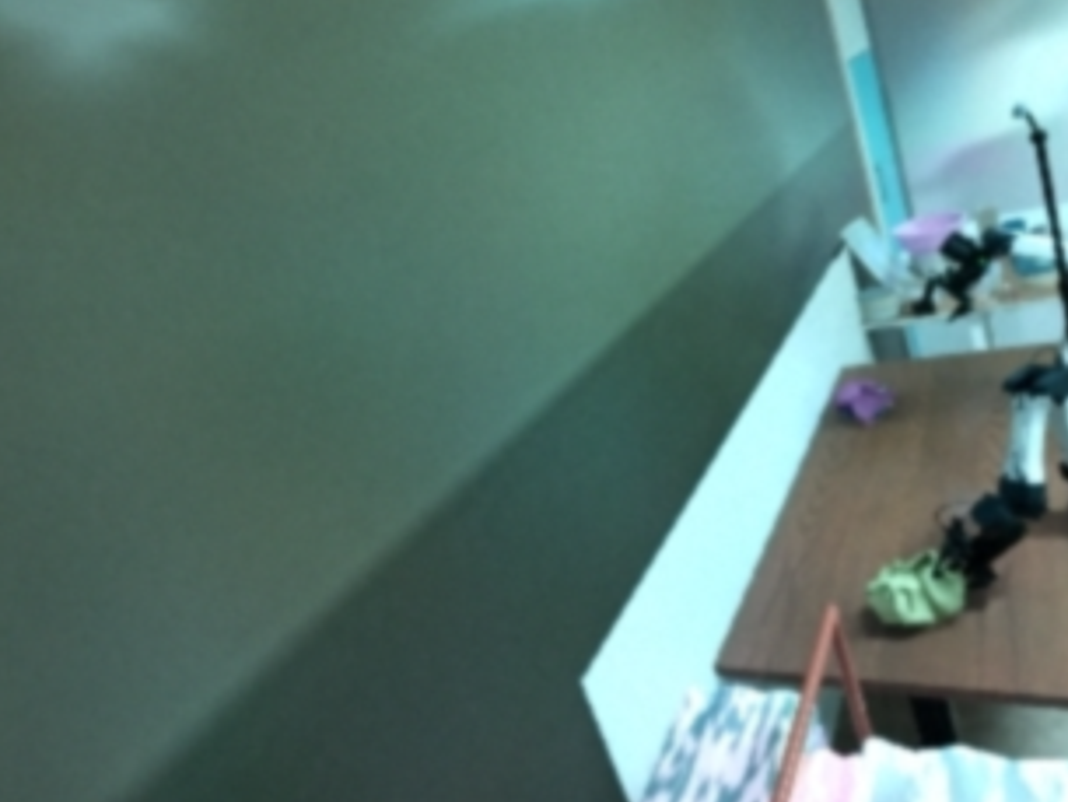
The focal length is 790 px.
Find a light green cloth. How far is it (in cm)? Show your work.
Location: (912, 579)
Opposite edges: (868, 604), (962, 578)
Size in pixels = sqrt((962 - 868)^2 + (604 - 578)^2) = 98 px
Real size: about 19.5 cm
Depth = focal length * real size / size in pixels = 790 * 19.5 / 98 = 157.2 cm
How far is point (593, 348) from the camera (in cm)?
151.7
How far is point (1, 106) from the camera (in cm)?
70.9
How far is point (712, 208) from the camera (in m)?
2.144
